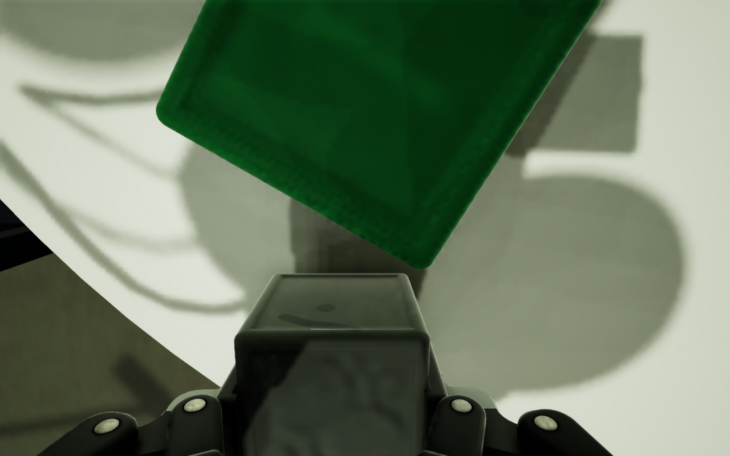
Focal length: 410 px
Q1. Find the distance between the spot at (502, 11) and the camera.
A1. 6.2 cm

Q2. What's the z-distance of the spot at (588, 337) from the camera?
A2. 18.6 cm

Q3. distance camera the spot at (381, 202)
A3. 6.8 cm

Q4. Which is closest to the camera between the spot at (55, 370) and the spot at (689, 423)?
A4. The spot at (689, 423)

